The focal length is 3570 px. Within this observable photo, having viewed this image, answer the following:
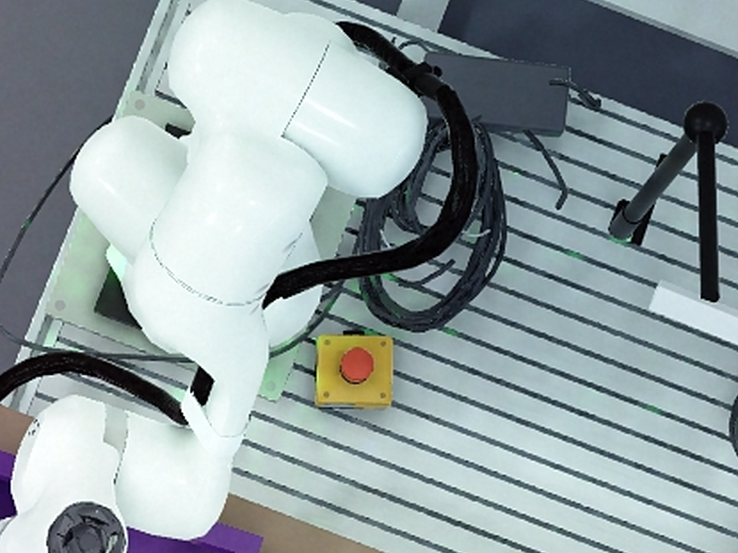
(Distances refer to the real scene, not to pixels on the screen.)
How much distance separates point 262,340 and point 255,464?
596mm

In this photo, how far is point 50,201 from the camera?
14.302ft

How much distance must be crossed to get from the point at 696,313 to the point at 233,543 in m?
0.672

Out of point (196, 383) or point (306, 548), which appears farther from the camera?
point (306, 548)

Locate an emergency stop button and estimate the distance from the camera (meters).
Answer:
[338, 377], 3.547 meters

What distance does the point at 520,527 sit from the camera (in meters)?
3.593

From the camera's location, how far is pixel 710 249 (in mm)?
2907

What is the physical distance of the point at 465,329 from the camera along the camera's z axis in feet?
11.873

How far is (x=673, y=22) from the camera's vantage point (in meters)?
3.644

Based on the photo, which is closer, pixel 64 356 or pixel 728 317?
pixel 728 317

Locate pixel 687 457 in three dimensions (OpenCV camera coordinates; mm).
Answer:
(323, 184, 3614)

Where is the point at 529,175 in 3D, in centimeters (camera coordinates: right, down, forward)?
(16.4, -10.4, 365.1)

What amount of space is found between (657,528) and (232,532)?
477 mm

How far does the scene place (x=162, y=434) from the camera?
3109 millimetres

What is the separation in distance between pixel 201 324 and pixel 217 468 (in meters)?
0.193

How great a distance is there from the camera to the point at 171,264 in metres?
2.919

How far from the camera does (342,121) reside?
2.907m
